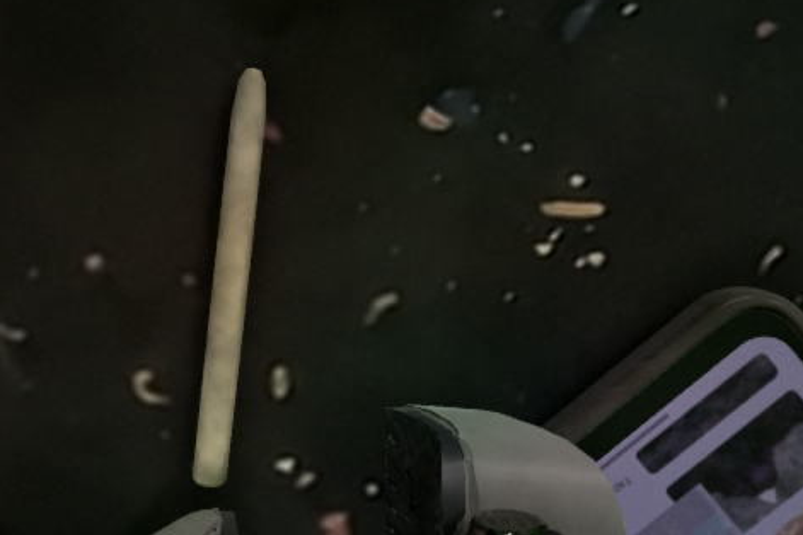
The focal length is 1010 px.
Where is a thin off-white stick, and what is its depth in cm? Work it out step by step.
Location: (229, 271)
Edges: (207, 487), (254, 68)
Size in pixels = sqrt((254 - 207)^2 + (487 - 68)^2) = 422 px
Real size ≈ 7.2 cm
Depth = focal length * real size / size in pixels = 1010 * 7.2 / 422 = 17.2 cm
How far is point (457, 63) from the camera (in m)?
0.171
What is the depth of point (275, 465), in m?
0.183
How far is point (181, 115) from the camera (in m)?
0.173
